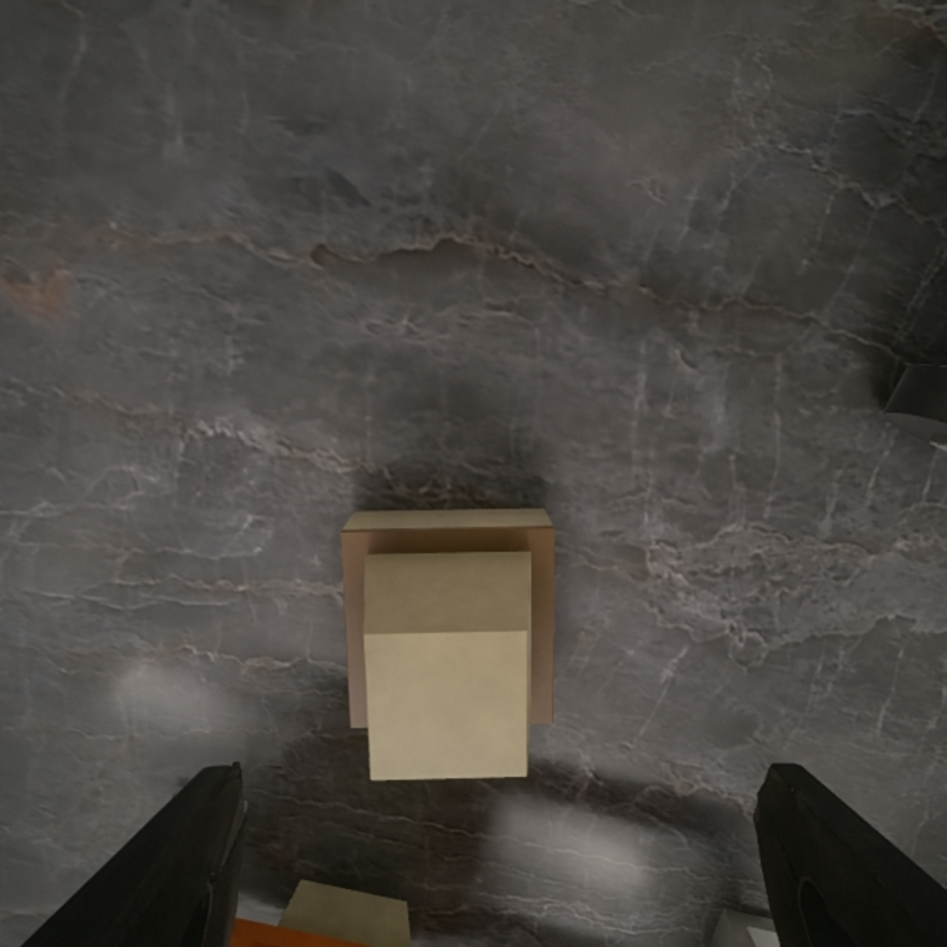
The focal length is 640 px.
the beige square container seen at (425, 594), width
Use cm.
5.0 cm
